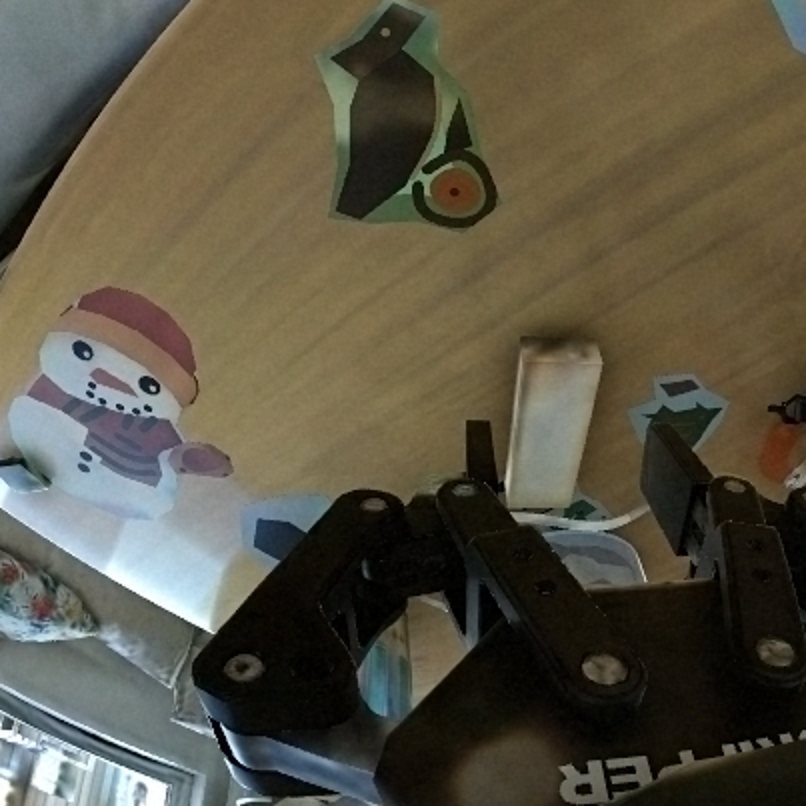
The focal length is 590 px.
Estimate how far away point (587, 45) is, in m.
0.131
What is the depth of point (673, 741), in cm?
6.4
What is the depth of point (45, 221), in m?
0.156
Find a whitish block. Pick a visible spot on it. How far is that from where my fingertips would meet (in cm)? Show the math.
Where the fingertips would meet: at (566, 450), depth ≈ 16.9 cm
Whitish block: at (535, 473), depth ≈ 22.2 cm
Forward = object depth - fingertip depth = 22.2 - 16.9 = 5.3 cm
Right of the fingertips ≈ -0.3 cm
Down from the fingertips ≈ 1.1 cm
Total distance = sqrt(forward^2 + right^2 + down^2) = sqrt(5.3^2 + (-0.3)^2 + 1.1^2) = 5.4 cm
